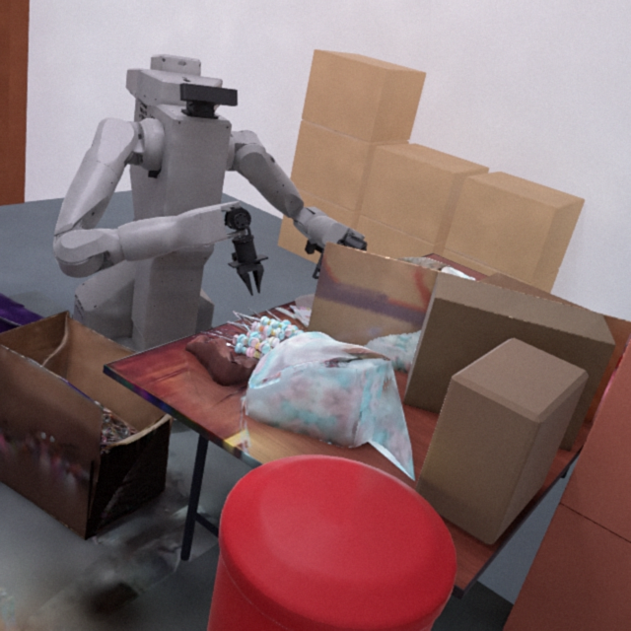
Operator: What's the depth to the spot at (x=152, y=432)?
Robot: 6.6 ft
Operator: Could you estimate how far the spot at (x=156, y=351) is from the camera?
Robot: 5.7 ft
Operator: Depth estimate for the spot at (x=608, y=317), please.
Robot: 5.7 ft
